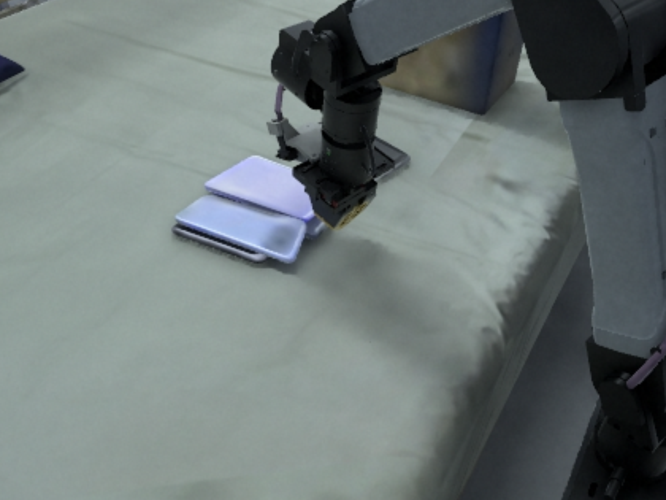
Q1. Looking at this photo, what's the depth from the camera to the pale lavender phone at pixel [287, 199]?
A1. The pale lavender phone at pixel [287, 199] is at a depth of 83.3 cm.

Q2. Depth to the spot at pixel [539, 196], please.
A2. The depth of the spot at pixel [539, 196] is 85.5 cm.

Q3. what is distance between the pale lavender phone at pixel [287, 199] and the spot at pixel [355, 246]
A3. The pale lavender phone at pixel [287, 199] and the spot at pixel [355, 246] sit about 11.6 cm from each other.

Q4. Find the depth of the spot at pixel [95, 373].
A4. Seen from the camera, the spot at pixel [95, 373] lies at a depth of 65.5 cm.

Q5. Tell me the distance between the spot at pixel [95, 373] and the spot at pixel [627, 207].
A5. Between the spot at pixel [95, 373] and the spot at pixel [627, 207], the distance is 52.8 cm.

